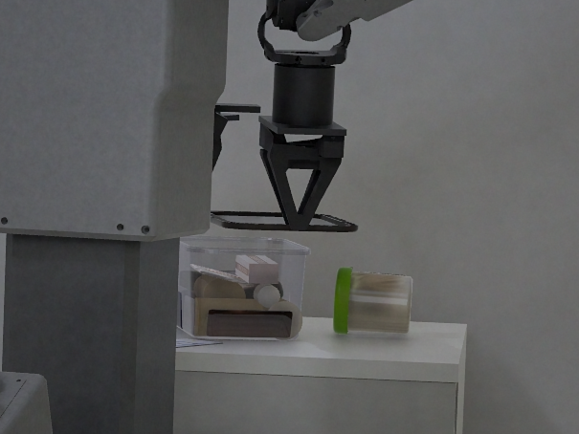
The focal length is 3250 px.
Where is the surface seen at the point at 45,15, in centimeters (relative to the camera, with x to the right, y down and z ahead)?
(-20.6, -17.0, 274.9)

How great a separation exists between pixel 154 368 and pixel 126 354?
0.187ft

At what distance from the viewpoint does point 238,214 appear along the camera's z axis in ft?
10.57

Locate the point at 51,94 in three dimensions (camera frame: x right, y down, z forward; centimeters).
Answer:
(-20.1, -10.4, 275.0)

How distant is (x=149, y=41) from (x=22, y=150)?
0.15 m

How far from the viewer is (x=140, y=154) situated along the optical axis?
8.954 feet

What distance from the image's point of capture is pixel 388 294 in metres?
3.34

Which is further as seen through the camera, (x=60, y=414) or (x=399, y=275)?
(x=399, y=275)

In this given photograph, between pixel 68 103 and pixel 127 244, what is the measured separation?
0.13 meters

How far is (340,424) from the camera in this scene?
3.12 meters

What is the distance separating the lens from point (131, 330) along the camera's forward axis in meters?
2.76

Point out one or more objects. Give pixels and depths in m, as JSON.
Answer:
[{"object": "clear plastic kit box", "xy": [220, 281], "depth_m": 3.244}, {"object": "green lidded swab tub", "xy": [386, 309], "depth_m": 3.341}, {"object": "black case lid", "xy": [266, 223], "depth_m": 3.125}]

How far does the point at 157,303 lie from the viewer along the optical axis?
2811 mm

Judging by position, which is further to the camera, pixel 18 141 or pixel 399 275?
pixel 399 275

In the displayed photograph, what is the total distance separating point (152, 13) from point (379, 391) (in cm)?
55.6

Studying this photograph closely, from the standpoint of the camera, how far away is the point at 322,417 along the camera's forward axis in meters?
3.12

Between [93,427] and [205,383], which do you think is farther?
[205,383]

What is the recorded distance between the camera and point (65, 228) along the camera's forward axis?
9.028ft
